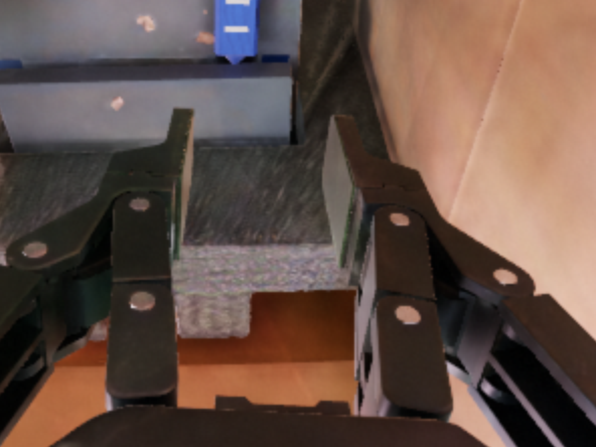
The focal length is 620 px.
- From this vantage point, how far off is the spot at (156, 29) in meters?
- Around 0.30 m.
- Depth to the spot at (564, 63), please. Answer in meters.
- Around 0.16 m.
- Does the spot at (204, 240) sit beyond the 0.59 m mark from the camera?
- No.
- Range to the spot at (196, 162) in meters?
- Around 0.32 m.
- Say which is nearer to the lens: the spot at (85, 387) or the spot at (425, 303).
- The spot at (425, 303).
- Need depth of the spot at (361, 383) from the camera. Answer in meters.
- Around 0.11 m.
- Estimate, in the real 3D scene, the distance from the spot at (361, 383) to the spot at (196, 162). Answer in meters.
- Around 0.23 m.
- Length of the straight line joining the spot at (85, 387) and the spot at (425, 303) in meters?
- Around 0.28 m.
